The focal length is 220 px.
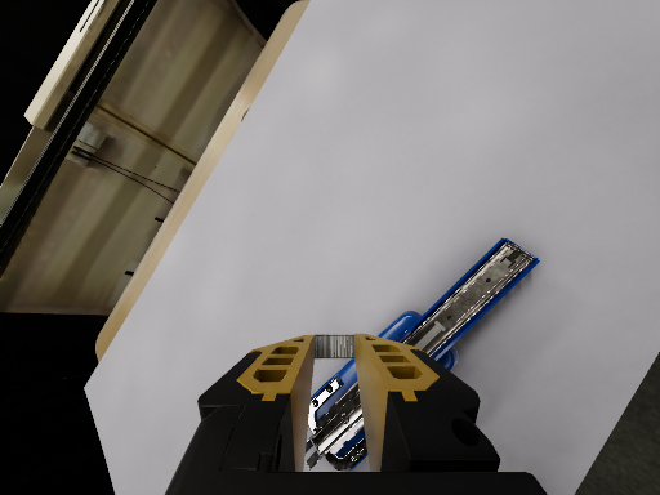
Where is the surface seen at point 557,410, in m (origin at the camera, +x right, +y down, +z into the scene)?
(0.142, 0.102, 0.136)

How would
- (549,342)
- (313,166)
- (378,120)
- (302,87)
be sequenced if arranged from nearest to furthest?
(549,342) → (378,120) → (313,166) → (302,87)

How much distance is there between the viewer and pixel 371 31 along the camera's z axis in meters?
0.286

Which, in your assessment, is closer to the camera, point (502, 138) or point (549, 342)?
point (549, 342)

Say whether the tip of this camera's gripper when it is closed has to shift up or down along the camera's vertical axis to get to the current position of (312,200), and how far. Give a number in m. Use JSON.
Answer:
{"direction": "up", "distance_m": 0.113}

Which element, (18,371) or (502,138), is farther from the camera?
(18,371)

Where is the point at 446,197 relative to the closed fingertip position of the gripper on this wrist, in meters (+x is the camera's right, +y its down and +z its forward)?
(0.102, -0.101, 0.070)

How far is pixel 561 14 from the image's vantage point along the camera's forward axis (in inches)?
7.41

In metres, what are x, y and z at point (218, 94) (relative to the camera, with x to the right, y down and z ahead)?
(-0.653, -0.895, 1.270)

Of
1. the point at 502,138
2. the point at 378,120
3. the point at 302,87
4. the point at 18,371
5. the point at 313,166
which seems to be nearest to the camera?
the point at 502,138

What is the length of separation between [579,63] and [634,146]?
83 millimetres

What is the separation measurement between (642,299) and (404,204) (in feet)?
0.524

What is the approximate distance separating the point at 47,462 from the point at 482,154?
77.65 inches

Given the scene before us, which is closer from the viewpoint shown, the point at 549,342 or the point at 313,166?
the point at 549,342

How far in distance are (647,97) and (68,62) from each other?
4.954 feet

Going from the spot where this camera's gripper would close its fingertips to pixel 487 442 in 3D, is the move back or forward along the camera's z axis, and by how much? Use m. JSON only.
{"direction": "back", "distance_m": 0.075}

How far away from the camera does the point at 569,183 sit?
0.523 feet

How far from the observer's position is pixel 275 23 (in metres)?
1.107

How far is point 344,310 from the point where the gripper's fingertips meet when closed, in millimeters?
87

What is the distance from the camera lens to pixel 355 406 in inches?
6.45

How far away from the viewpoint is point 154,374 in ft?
1.023

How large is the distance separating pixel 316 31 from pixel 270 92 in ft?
0.373

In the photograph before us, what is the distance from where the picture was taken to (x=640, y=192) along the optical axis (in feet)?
0.467

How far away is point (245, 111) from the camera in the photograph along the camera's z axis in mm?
404

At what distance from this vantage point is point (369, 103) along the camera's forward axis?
0.260m

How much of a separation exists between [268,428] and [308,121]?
0.330m

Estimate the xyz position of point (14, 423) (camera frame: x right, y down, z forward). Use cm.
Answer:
(-140.1, 78.2, 96.4)
